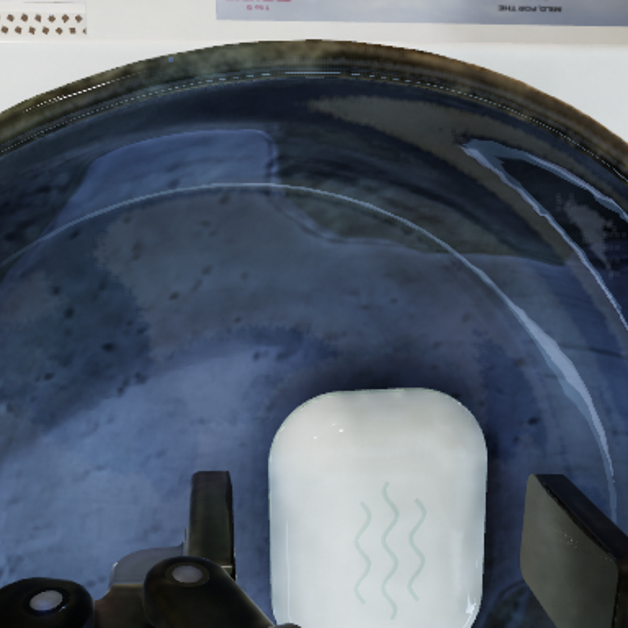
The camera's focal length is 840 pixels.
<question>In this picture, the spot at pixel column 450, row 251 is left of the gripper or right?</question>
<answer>Right</answer>
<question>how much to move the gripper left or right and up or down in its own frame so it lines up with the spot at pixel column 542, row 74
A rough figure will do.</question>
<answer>Right: 4 cm, up: 9 cm</answer>
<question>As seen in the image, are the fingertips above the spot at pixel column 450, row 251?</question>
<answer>No</answer>
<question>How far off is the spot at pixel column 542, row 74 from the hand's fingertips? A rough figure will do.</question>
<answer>About 10 cm</answer>
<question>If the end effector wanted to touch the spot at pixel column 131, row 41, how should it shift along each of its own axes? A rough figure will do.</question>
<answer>Left: 5 cm, up: 9 cm, forward: 2 cm</answer>
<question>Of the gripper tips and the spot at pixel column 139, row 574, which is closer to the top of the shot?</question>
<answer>The gripper tips</answer>
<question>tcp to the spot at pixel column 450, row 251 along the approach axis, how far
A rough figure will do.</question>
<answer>About 1 cm</answer>
